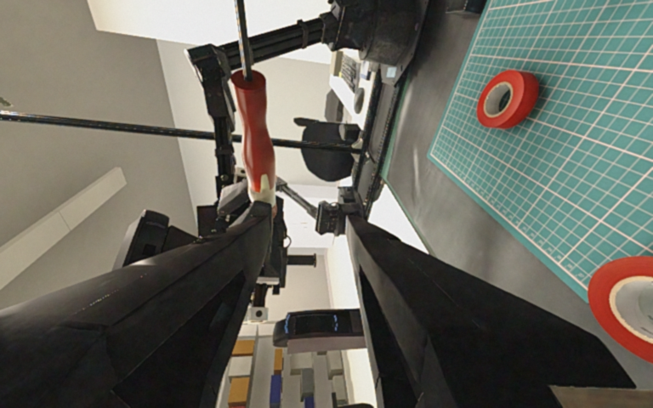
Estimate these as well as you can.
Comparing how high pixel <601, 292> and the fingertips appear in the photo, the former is lower.
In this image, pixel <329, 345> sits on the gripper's right.
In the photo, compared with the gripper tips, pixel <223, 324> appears lower.
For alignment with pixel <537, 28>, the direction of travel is right.
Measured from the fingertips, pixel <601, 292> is 20.0 centimetres away.
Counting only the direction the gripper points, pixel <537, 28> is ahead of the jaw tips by 21.7 centimetres.
